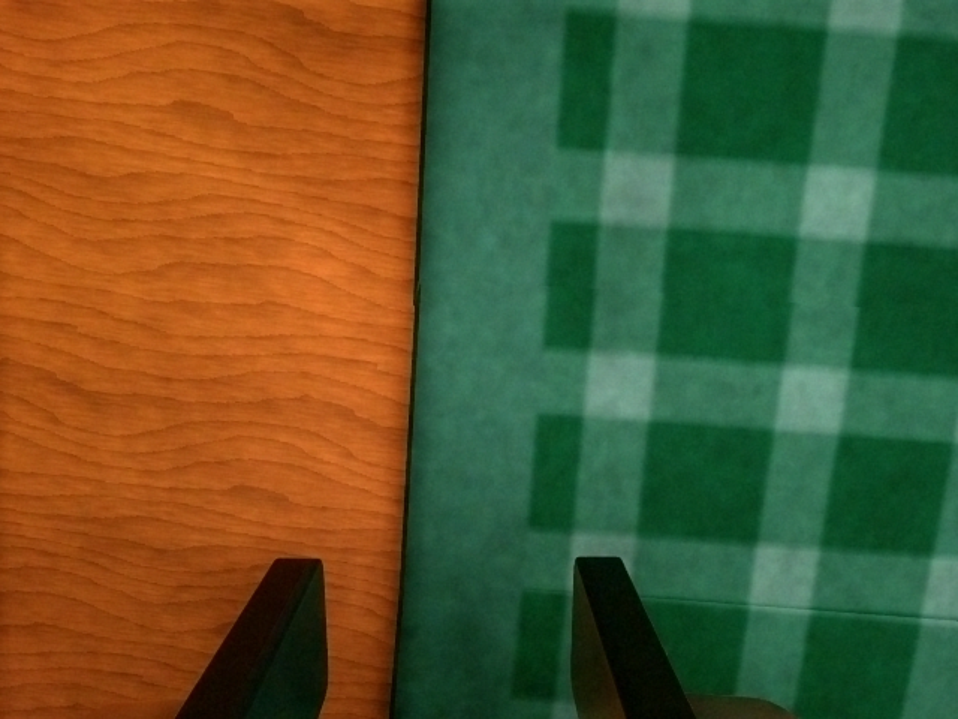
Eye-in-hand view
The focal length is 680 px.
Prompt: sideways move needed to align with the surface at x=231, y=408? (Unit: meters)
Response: Should be 0.050m left.

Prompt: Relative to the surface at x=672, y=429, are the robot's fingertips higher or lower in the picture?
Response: The robot's fingertips are lower in the picture.

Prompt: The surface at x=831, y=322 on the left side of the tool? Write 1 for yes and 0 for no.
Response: 0

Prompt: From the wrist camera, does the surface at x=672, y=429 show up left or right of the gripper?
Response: The surface at x=672, y=429? right.

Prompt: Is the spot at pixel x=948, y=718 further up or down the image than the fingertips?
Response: In the image, the spot at pixel x=948, y=718 appears further down.

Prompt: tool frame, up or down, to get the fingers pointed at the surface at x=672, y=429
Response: Move up.

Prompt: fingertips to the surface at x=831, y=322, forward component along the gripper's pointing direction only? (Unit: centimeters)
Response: About 4.5cm along the axis.

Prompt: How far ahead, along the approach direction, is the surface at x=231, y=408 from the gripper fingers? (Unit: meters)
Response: About 0.048m.

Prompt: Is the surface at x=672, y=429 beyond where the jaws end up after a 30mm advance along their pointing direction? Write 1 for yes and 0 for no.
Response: 1

